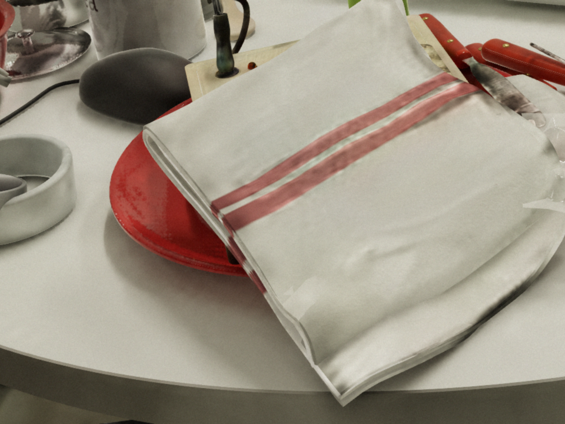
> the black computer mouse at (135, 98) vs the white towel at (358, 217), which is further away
the black computer mouse
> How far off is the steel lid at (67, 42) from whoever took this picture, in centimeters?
around 95.3 cm
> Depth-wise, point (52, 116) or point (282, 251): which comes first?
point (282, 251)
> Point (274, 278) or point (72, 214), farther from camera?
point (72, 214)
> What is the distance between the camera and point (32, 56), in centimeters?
around 93.5 cm
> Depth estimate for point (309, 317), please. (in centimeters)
around 53.2 cm
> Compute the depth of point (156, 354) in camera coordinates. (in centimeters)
around 59.7 cm
